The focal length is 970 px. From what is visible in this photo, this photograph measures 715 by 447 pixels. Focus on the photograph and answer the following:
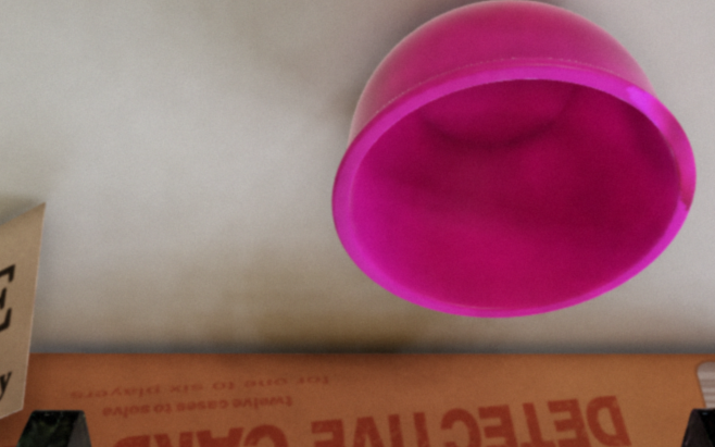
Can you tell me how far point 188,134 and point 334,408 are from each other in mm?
80

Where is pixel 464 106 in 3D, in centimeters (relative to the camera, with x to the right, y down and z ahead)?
(2.1, -2.3, 18.7)

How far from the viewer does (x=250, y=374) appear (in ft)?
0.797

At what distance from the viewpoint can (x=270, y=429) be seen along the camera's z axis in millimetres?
232

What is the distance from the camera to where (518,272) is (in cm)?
18.5

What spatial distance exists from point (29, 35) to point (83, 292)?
0.246 ft

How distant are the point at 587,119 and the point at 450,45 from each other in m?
0.046

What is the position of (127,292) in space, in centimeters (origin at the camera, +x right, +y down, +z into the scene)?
(-5.5, 1.6, 23.3)

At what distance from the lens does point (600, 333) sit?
0.800 ft

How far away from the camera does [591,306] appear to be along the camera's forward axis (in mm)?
236

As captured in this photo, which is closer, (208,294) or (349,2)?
(349,2)

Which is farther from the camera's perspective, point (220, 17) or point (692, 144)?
point (692, 144)

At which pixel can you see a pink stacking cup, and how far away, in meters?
(521, 140), 0.194 meters

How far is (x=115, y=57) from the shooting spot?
0.182m

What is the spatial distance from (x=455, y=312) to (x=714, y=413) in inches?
2.26

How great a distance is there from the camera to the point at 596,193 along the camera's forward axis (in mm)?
184

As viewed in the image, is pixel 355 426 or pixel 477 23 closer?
pixel 477 23

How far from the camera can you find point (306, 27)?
6.97 inches
